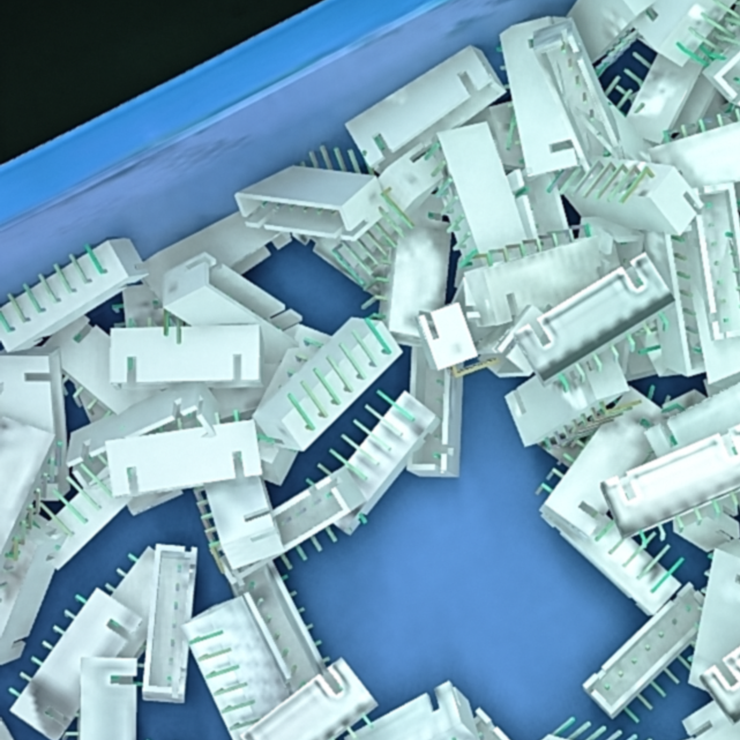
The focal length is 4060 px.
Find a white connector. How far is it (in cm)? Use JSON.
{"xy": [567, 330], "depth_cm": 51.8}
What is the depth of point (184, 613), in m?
0.544
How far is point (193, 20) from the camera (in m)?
0.567
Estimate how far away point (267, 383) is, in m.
0.546
